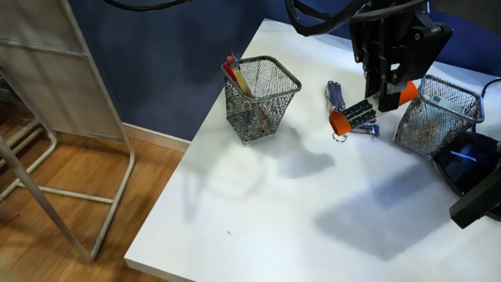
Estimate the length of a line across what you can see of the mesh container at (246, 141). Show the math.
Actual size ≈ 13.4 cm
Edges: (258, 56), (267, 137)
Apparent size = √((267 − 258)² + (137 − 56)²) = 81 px
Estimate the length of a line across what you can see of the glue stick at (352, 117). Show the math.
Actual size ≈ 6.1 cm
Edges: (332, 128), (378, 104)
Apparent size = √((378 − 332)² + (128 − 104)²) = 52 px
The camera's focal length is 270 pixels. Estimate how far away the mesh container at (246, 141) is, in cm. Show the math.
Distance from the camera = focal length × actual size / apparent size = 270 × 13.4 / 81 = 44.7 cm
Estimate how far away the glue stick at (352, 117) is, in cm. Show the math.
Distance from the camera = focal length × actual size / apparent size = 270 × 6.1 / 52 = 31.7 cm
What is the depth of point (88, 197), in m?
1.112
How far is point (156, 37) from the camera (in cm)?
96.4
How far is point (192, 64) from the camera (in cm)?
100.8
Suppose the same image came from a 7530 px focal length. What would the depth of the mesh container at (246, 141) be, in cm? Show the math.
Distance from the camera = focal length × actual size / apparent size = 7530 × 13.4 / 81 = 1245.7 cm
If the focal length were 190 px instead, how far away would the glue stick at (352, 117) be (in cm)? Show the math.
Distance from the camera = focal length × actual size / apparent size = 190 × 6.1 / 52 = 22.3 cm
